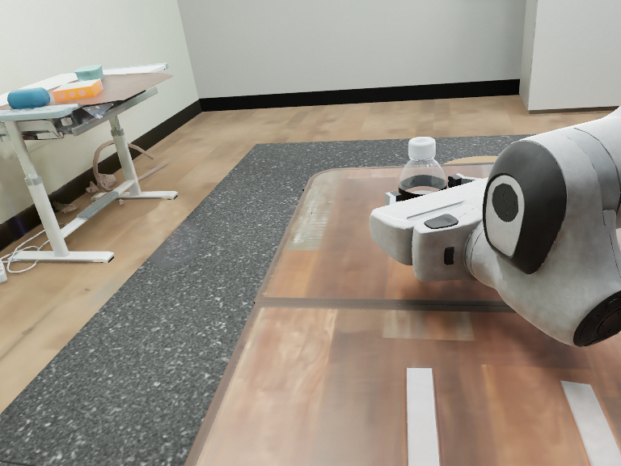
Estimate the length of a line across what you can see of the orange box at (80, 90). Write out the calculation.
Physical size ~ 19.1 cm
Opposite edges: (52, 94), (102, 87)
Apparent size = sqrt((102 - 52)**2 + (94 - 87)**2) = 50 px
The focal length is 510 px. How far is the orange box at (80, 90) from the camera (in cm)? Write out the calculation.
Distance = focal length * physical size / apparent size = 510 * 19.1 / 50 = 194.8 cm
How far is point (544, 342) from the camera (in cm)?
51.8
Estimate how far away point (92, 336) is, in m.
1.749
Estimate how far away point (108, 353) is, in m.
1.659
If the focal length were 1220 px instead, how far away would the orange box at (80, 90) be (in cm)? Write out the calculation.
Distance = focal length * physical size / apparent size = 1220 * 19.1 / 50 = 466.0 cm
